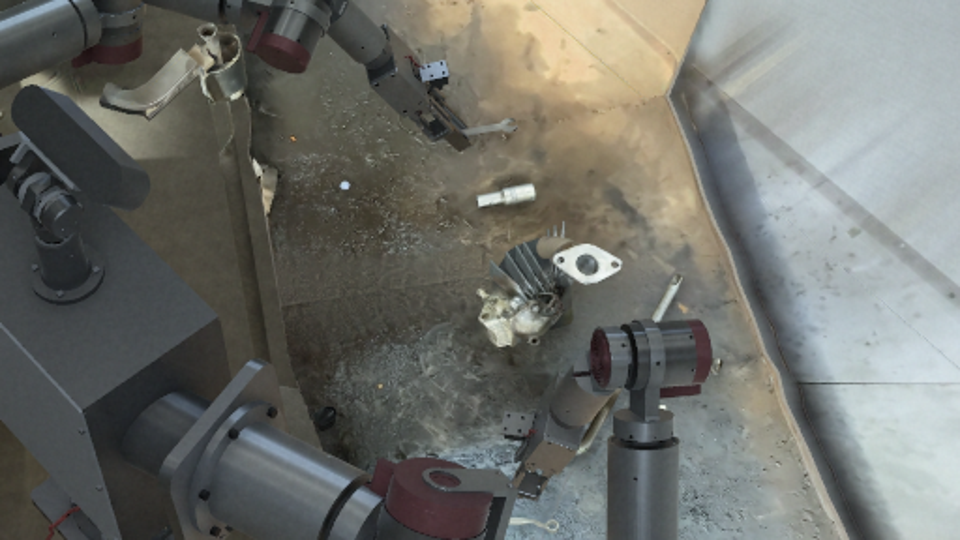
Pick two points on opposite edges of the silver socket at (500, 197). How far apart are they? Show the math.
Physical size ≈ 7.6 cm
Opposite edges: (476, 202), (534, 191)
Size in the image = √((534 - 476)² + (202 - 191)²) = 59 px
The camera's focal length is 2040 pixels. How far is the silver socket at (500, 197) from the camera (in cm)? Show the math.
Depth = focal length × physical size / size in the image = 2040 × 7.6 / 59 = 262.8 cm
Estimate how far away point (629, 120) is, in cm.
273.8
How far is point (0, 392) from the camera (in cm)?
209.7
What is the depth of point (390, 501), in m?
1.815
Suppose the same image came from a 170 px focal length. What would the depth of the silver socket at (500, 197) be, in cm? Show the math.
Depth = focal length × physical size / size in the image = 170 × 7.6 / 59 = 21.9 cm
